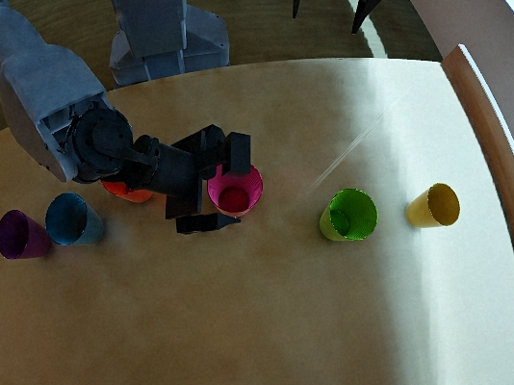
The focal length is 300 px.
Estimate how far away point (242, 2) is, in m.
1.52
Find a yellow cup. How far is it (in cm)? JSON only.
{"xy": [443, 203], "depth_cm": 50.0}
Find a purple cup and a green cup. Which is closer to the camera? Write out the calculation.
Purple cup: pixel (18, 228), depth ≈ 35.4 cm
Green cup: pixel (347, 218), depth ≈ 50.2 cm
Compare the depths: 35.4 < 50.2
Answer: purple cup
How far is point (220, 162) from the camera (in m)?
0.29
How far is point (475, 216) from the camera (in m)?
0.57
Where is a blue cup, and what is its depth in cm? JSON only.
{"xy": [66, 225], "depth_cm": 37.4}
